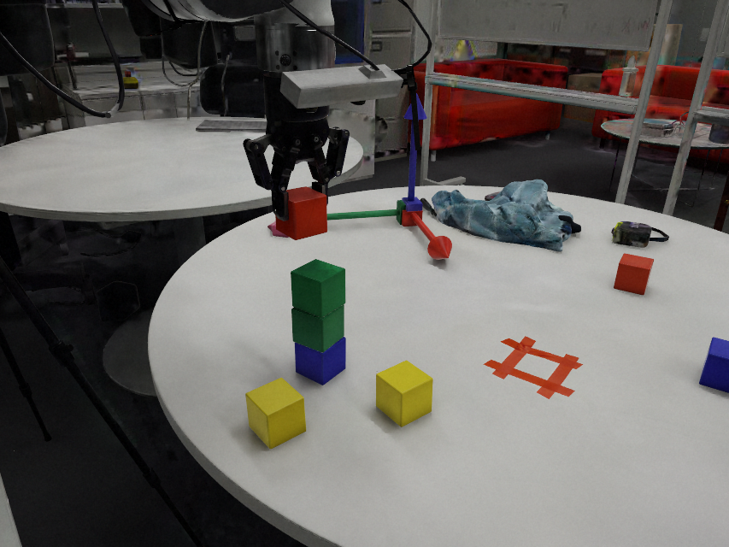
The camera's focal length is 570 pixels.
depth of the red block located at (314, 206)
70.6 centimetres
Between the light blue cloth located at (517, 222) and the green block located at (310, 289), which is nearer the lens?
the green block
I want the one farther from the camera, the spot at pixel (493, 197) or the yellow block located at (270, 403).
the spot at pixel (493, 197)
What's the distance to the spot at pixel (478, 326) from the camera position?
88.4 centimetres
